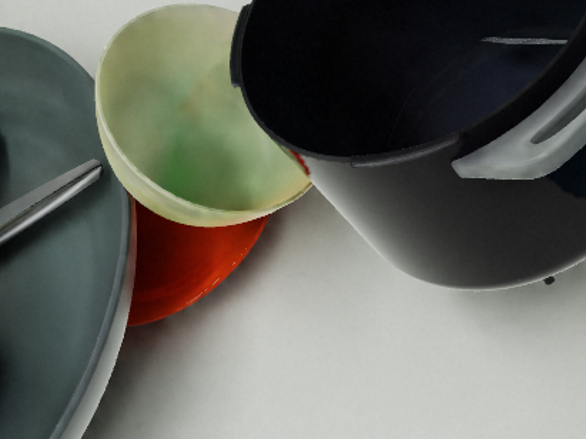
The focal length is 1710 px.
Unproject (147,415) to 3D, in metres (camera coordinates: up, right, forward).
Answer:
(-0.067, -0.050, 0.585)

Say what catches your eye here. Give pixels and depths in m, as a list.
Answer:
- utensil (19, 214): 0.623 m
- black pot (502, 111): 0.442 m

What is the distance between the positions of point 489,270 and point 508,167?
0.199 feet

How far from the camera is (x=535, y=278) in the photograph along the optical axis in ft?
1.633

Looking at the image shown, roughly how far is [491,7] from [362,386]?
130mm

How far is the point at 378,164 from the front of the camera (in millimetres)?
451

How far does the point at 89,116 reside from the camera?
24.63 inches

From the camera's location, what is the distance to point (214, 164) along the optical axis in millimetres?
595

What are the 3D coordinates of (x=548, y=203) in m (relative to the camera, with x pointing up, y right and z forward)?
(0.004, 0.069, 0.472)

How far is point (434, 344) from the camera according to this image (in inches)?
21.60

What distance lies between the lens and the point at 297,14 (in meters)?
0.529

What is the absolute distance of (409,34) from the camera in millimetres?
561

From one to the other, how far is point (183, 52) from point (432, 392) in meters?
0.148

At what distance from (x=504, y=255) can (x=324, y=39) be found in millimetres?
98

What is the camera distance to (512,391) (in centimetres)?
52.8
